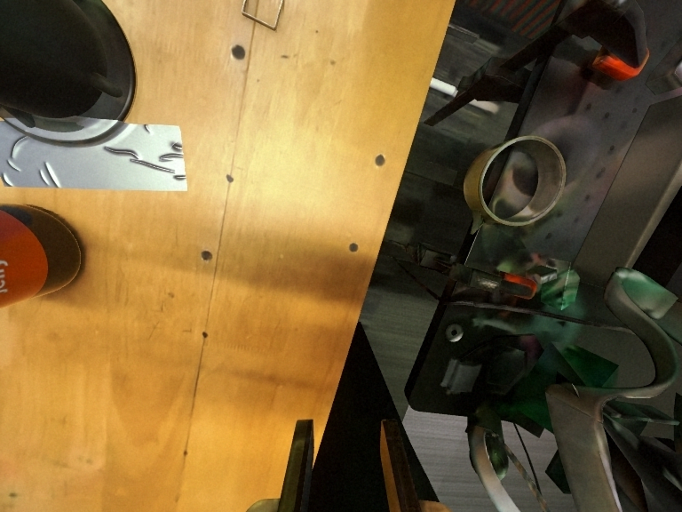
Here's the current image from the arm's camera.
What's the depth of the spot at pixel (156,219) in this frame? Roughly is fine.
Answer: 17 cm.
Where along the depth axis is the tape roll located at (548,196), counting from the camera? Roughly is fine.
Answer: 21 cm.
Could you check which is nearer to the camera, the spot at pixel (376,212) or the spot at pixel (388,315)?
Answer: The spot at pixel (376,212).
am i right that the spot at pixel (646,10) is further from camera than the spot at pixel (459,141)
Answer: No.
What's the camera depth reading for the spot at pixel (173,397)? Roughly is fine.
Answer: 21 cm.
The spot at pixel (286,76) — depth? Roughly is fine.
Answer: 16 cm.
